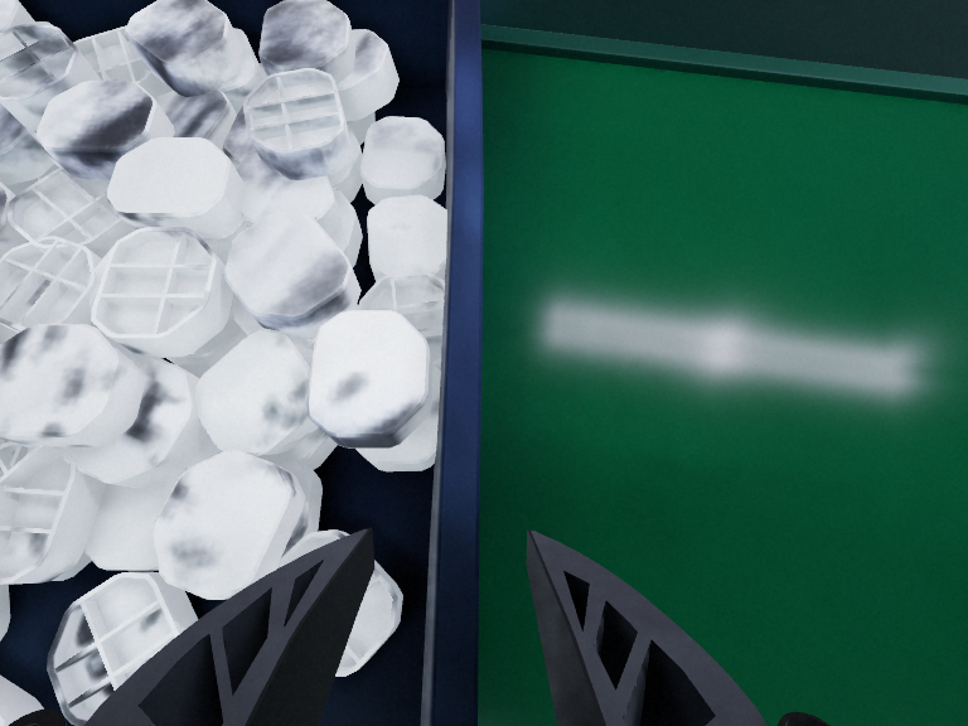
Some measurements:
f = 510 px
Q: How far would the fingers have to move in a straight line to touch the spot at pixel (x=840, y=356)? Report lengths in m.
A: 0.217 m
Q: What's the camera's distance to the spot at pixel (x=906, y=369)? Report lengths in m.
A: 0.238 m
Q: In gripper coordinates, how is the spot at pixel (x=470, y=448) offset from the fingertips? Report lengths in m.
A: Right 0.005 m, up 0.019 m and forward 0.026 m
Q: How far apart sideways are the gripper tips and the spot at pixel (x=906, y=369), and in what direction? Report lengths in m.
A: Right 0.206 m
